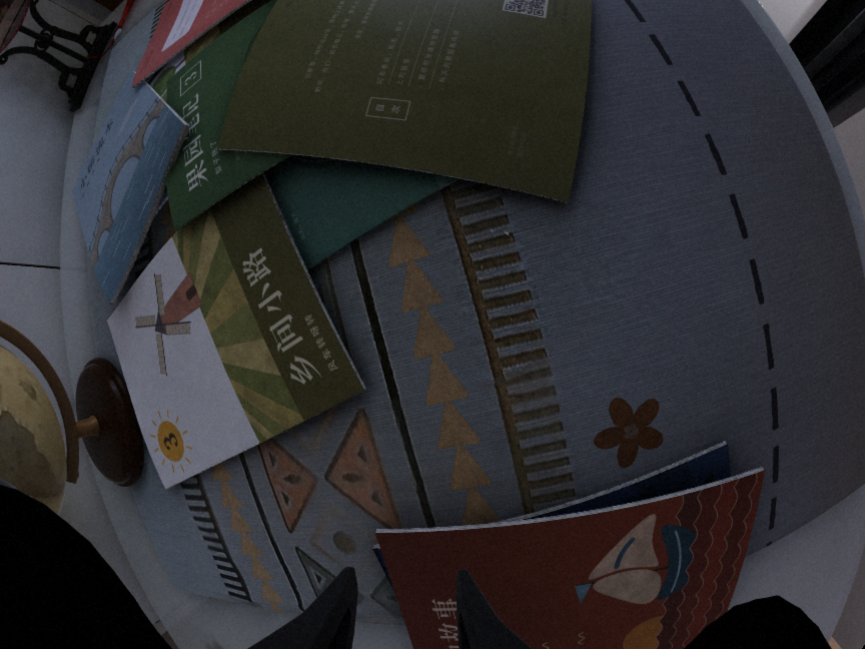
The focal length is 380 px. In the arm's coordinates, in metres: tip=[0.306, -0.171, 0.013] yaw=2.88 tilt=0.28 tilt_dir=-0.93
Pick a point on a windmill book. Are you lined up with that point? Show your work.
Windmill book: at (187, 343)
Where the gripper would land: (452, 473)
Error right in the picture ≈ -0.197 m
Error up in the picture ≈ 0.070 m
Picture right, in the arm's axes = (cos(yaw), sin(yaw)) = (cos(2.88), sin(2.88)) = (-0.966, 0.259)
Picture up, in the arm's axes = (-sin(yaw), cos(yaw)) = (-0.259, -0.966)
Move = error right × picture right + error up × picture up = -0.197 × (-0.966, 0.259) + 0.070 × (-0.259, -0.966) = (0.172, -0.119) m
New position = tip + move = (0.306, -0.171) + (0.172, -0.119) = (0.478, -0.290) m
Distance to move = √(0.172² + (-0.119)²) = 0.209 m
Lined up (within 0.02 m)? 0.209 ≥ 0.02, so no
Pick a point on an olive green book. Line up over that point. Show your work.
Olive green book: at (368, 92)
Where the gripper would land: (452, 473)
Error right in the picture ≈ -0.045 m
Error up in the picture ≈ 0.222 m
Picture right, in the arm's axes = (cos(yaw), sin(yaw)) = (cos(2.88), sin(2.88)) = (-0.966, 0.259)
Picture up, in the arm's axes = (-sin(yaw), cos(yaw)) = (-0.259, -0.966)
Move = error right × picture right + error up × picture up = -0.045 × (-0.966, 0.259) + 0.222 × (-0.259, -0.966) = (-0.014, -0.226) m
New position = tip + move = (0.306, -0.171) + (-0.014, -0.226) = (0.292, -0.397) m
Distance to move = √((-0.014)² + (-0.226)²) = 0.226 m
Lined up to begin with (within 0.02 m)? 0.226 ≥ 0.02, so no
